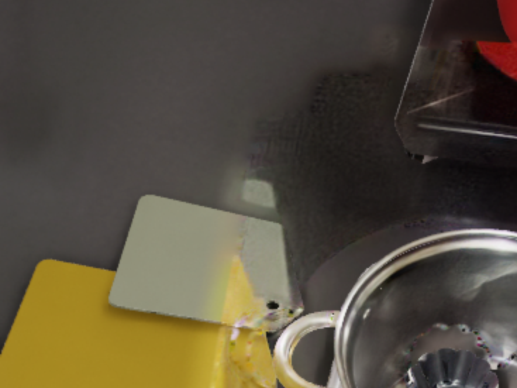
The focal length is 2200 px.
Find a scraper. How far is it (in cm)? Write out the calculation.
Position in the image: (234, 274)
Opposite edges: (123, 249), (296, 278)
Apparent size = sqrt((296 - 123)**2 + (278 - 249)**2) = 175 px
True size ~ 13.0 cm
Depth = focal length * true size / apparent size = 2200 * 13.0 / 175 = 163.4 cm
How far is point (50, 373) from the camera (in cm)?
155.0
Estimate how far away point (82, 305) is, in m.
1.59
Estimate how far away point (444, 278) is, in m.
1.52
